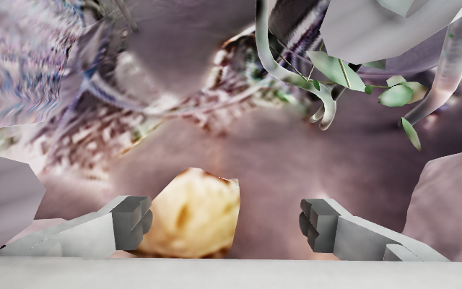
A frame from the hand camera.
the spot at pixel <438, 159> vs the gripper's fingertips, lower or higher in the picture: higher
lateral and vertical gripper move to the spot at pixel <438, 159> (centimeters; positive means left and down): [-14.6, -1.7]
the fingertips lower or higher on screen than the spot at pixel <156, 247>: higher
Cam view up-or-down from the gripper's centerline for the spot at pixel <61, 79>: up
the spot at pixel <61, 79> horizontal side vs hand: left
